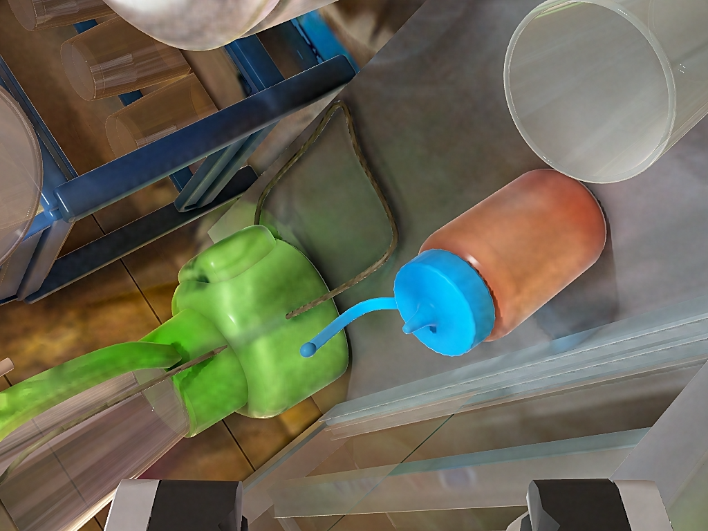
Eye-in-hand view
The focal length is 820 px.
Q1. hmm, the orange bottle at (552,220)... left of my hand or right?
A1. Right

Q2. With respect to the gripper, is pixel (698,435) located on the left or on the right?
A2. Right

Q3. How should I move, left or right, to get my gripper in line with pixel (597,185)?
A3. Right

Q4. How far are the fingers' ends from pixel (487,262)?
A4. About 0.341 m

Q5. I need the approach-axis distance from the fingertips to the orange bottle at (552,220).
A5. About 0.321 m

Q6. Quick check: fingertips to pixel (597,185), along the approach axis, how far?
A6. About 0.351 m

